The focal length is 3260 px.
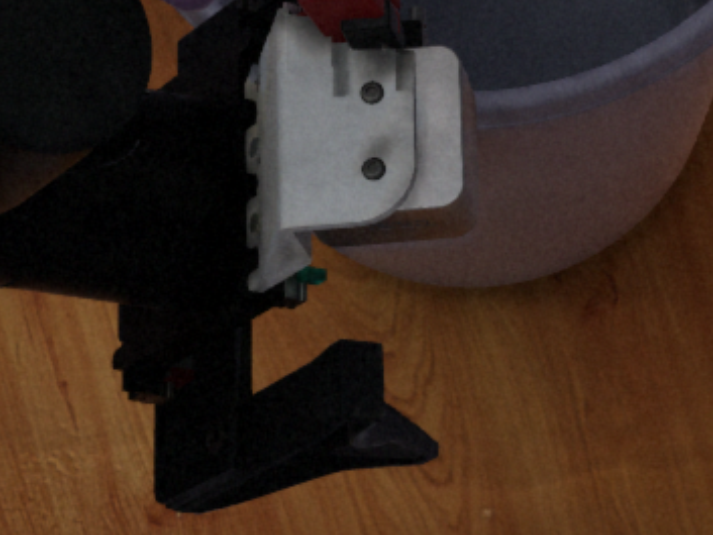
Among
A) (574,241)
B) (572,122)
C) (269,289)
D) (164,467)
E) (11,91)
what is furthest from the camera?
(574,241)

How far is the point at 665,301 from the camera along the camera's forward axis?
1289 millimetres

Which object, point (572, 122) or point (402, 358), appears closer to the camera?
point (572, 122)

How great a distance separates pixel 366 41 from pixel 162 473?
162 mm

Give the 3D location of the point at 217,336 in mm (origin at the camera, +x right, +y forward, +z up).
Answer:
(-36, 853, -18)

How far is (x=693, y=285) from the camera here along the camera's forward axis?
4.235ft

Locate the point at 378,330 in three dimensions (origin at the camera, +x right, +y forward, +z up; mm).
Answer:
(9, 1291, -25)

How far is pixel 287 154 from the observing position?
78.2cm

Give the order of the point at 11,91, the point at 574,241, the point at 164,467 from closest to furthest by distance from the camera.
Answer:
the point at 11,91 < the point at 164,467 < the point at 574,241

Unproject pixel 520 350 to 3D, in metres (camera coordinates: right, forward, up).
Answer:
(0.064, 1.286, -0.033)

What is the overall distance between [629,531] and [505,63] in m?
0.198

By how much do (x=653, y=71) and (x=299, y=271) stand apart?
246mm

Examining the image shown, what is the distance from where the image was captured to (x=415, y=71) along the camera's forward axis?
786 millimetres

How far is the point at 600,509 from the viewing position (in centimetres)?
126.5

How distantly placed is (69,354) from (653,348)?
0.756ft

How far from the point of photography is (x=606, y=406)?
4.190 feet

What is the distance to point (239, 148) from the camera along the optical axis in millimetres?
837

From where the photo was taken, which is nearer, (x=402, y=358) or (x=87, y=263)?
(x=87, y=263)

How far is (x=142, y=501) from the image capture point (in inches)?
50.13

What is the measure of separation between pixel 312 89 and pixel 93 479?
515 millimetres

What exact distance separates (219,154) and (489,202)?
0.331 m

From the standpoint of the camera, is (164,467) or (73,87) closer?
(73,87)

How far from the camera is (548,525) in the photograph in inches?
49.75
